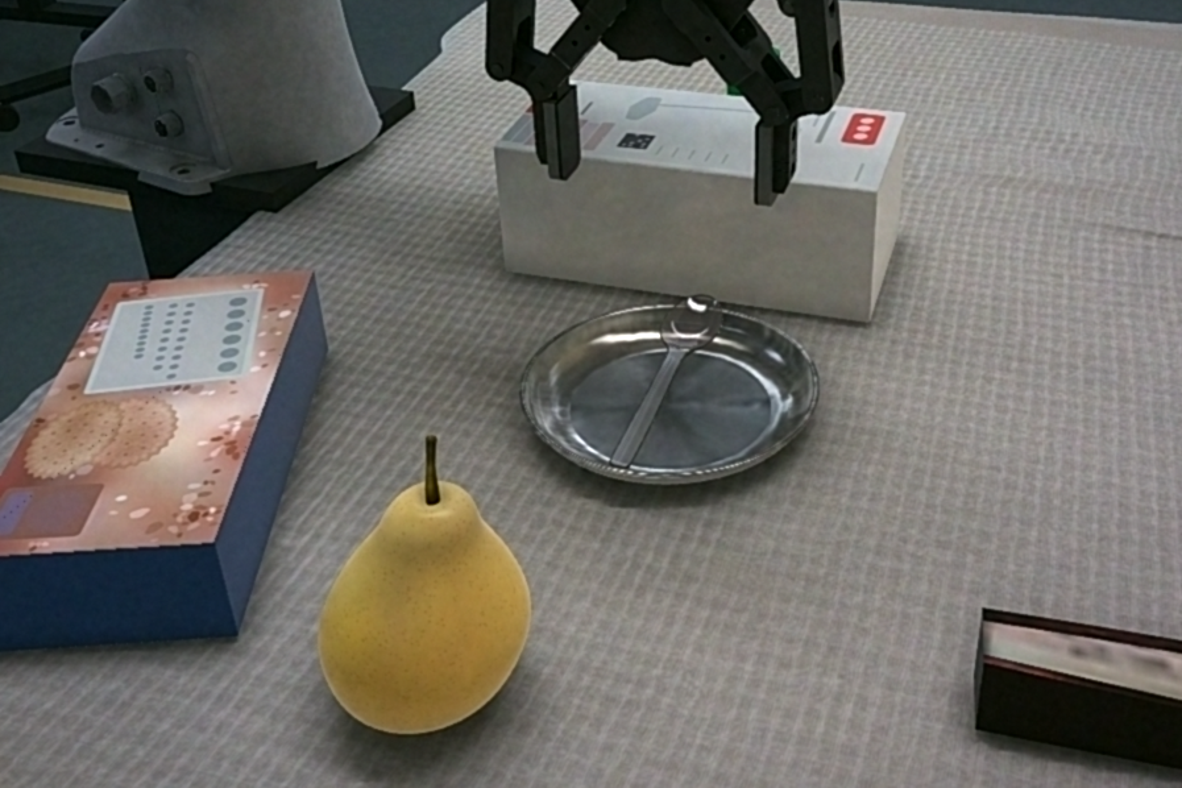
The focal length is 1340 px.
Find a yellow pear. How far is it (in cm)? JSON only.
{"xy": [385, 662], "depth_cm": 43.5}
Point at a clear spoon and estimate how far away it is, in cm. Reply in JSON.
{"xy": [691, 326], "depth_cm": 67.8}
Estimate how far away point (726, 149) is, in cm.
70.6
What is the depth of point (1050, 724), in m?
0.458
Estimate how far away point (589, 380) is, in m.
0.658
